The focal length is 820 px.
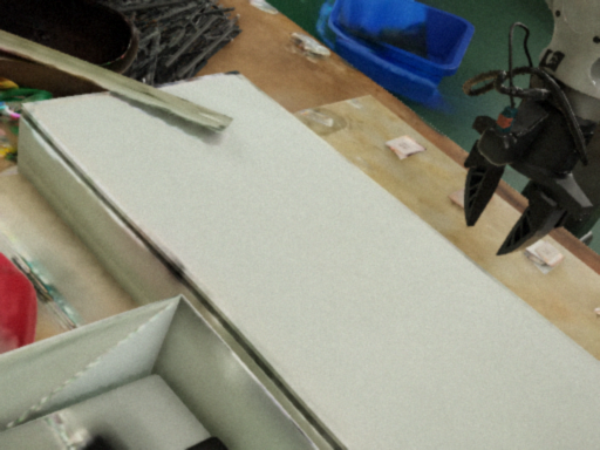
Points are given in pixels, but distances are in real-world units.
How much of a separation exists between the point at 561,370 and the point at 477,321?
3.05 inches

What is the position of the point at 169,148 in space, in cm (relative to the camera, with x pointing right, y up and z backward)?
(-11.4, 6.7, -71.3)

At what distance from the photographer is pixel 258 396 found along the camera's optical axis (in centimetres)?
47.2

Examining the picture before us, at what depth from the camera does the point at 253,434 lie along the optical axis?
483 millimetres

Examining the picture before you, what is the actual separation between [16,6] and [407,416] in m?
0.580

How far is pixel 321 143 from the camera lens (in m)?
0.816

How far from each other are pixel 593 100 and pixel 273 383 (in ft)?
1.244

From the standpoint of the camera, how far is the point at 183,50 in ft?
3.162

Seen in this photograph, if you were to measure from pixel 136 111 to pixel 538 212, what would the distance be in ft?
1.250

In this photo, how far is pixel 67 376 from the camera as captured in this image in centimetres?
47.2

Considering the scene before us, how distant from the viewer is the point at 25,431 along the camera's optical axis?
45.7cm

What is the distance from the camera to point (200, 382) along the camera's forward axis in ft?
1.658

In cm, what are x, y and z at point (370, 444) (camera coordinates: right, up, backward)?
(4.6, -14.2, -53.0)

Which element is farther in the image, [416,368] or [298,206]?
[298,206]

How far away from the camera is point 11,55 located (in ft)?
2.663

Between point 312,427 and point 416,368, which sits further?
point 416,368

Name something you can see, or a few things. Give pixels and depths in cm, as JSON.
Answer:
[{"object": "pale green strip", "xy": [202, 115], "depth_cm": 74.8}]

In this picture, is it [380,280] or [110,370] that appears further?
[380,280]
